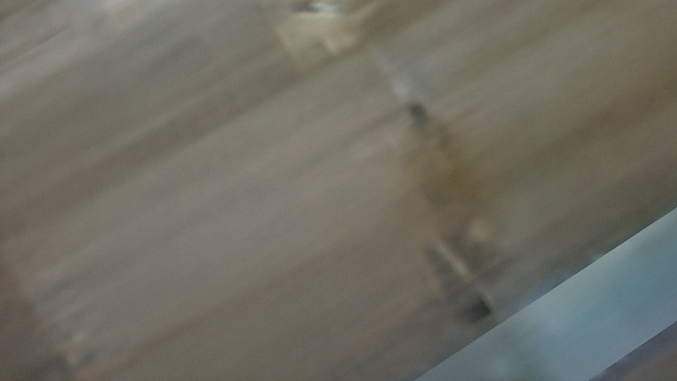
[request] Pixel (x=422, y=123) closer than 6 centimetres to the lens? (yes/no)
[reply] No
[request] Pixel (x=271, y=123) closer than 20 centimetres to the lens? (yes/no)
[reply] Yes
[request] Pixel (x=72, y=132) closer than 7 centimetres to the lens? (yes/no)
[reply] No
[request] Pixel (x=595, y=167) closer than 10 centimetres to the lens? (yes/no)
[reply] No
